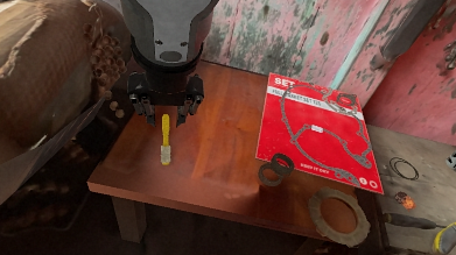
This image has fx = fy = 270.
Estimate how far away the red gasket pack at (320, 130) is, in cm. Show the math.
Physical size ≈ 23.3 cm
Edge pixels: (262, 114), (371, 145)
Size in the image = √((371 - 262)² + (145 - 114)²) = 113 px
Depth = focal length × physical size / size in the image = 270 × 23.3 / 113 = 55.7 cm
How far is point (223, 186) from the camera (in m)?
0.418
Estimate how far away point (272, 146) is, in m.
0.496
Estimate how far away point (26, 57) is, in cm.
32.1
